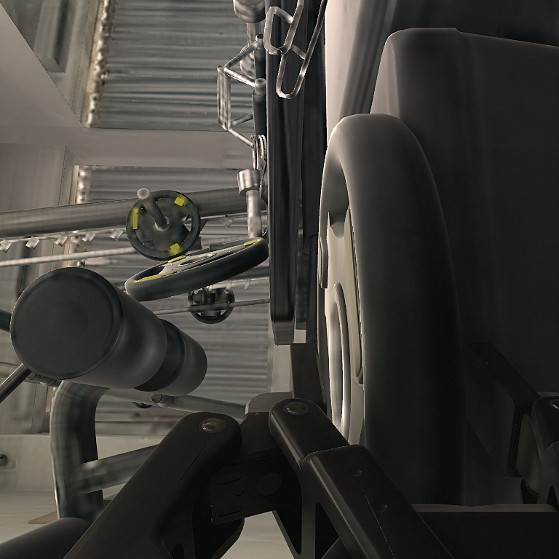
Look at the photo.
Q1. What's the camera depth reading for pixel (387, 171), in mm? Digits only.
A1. 163

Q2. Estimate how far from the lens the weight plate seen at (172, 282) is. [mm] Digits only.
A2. 852

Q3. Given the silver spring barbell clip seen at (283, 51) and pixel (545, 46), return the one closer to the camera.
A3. pixel (545, 46)

